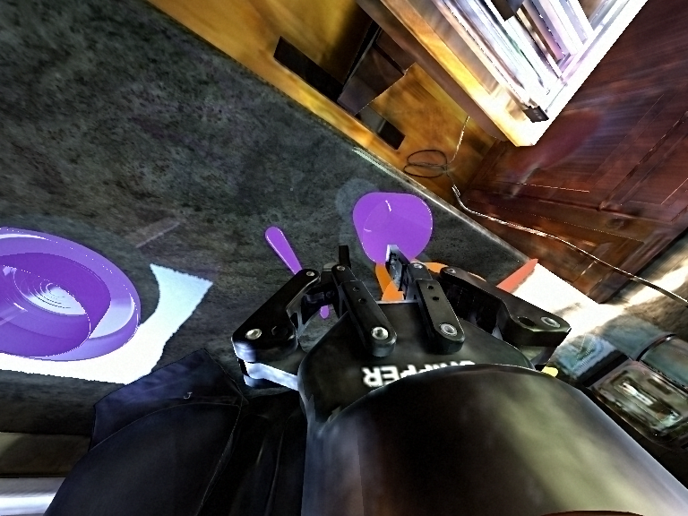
depth at the purple plastic utensil at 288,254 - 28.1cm
forward distance from the jaw tips along the approach axis to the purple cup at 410,212 - 7.9cm
EE-frame delta to the spot at 214,371 - Left 23.3cm, then down 25.2cm, then forward 8.8cm
in-plane offset from the gripper's centerline to the purple cup at 410,212 - Right 6.6cm, then up 1.6cm
the spot at 244,408 alignment move from the tool axis - Left 20.4cm, then down 35.6cm
Vertical end effector aim correction toward the spot at 273,416 (wrist cam) - Down
